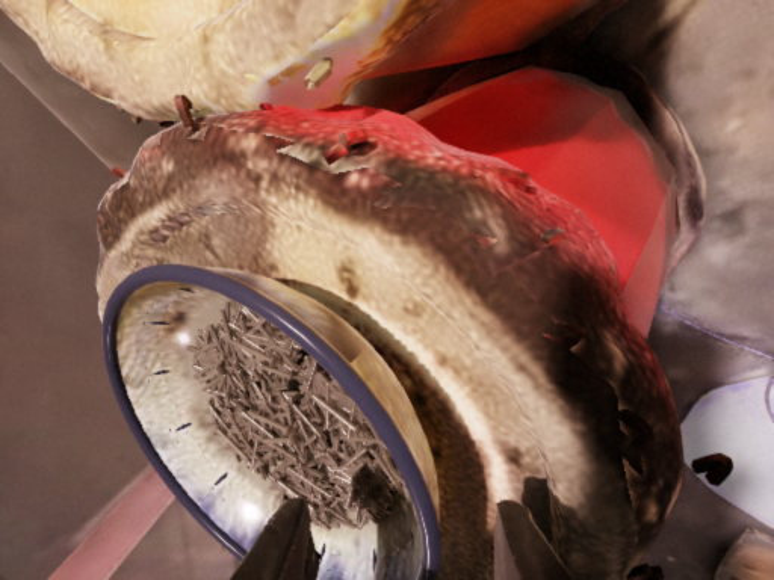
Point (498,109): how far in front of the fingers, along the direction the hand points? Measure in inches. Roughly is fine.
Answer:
6 in more.
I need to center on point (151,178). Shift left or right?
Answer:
Pretty sure it's left.
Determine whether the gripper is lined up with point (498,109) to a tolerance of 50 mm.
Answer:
no
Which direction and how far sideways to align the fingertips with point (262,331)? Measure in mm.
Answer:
32 mm to the left.
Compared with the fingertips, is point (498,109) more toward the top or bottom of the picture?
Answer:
Point (498,109) is nearer the top of the picture than the fingertips.
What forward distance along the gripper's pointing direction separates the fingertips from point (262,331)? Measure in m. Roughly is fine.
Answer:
Estimated 0.03 m.
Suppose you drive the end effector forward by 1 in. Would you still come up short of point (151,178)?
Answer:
yes
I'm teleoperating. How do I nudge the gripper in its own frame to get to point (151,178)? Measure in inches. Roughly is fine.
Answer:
Move 3 in to the left, 2 in up and 2 in forward.
